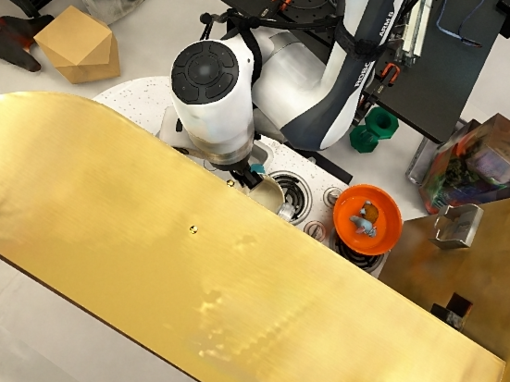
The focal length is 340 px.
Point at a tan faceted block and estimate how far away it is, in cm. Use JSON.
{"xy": [84, 55], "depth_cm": 119.1}
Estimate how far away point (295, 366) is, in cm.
32.1
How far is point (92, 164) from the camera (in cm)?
33.5
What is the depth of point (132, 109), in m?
0.781
